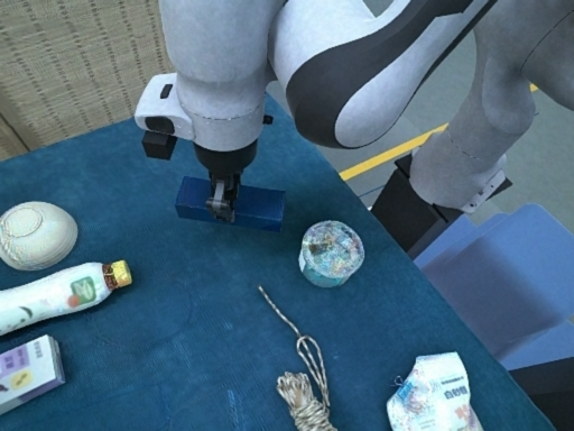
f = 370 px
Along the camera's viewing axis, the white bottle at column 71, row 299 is 52 cm out.
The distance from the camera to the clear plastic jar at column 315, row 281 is 62 cm.
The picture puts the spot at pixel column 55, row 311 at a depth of 53 cm.
